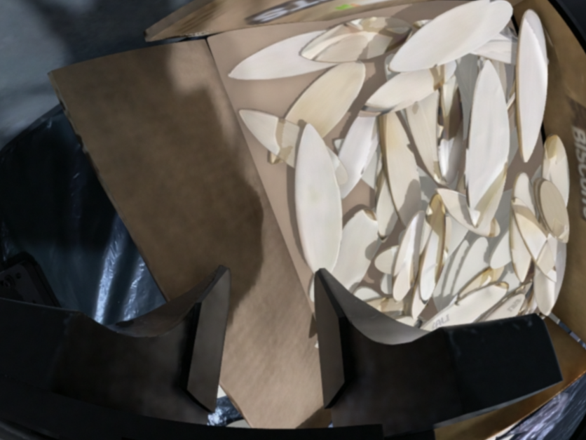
Which one's nearer, the surface at (232, 278) or the surface at (446, 321)? Answer in JSON.
Answer: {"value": "surface at (232, 278)"}
Which one's nearer, the surface at (355, 306) or the surface at (164, 279)? Answer in JSON.
Answer: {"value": "surface at (355, 306)"}
Which one's nearer, the surface at (536, 279) or the surface at (521, 183)? Answer in JSON.
Answer: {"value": "surface at (521, 183)"}
The surface at (219, 220) is how far from the camera in centimetres? Answer in JSON.
Answer: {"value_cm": 17.1}
Judging from the image, how far is the surface at (446, 321) from the surface at (355, 306) in centimetres? Answer in JSON.
Answer: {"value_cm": 16.7}
Straight-line distance, the surface at (232, 278) to the surface at (536, 279) in centimetres? Answer in JSON.
Answer: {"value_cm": 25.5}
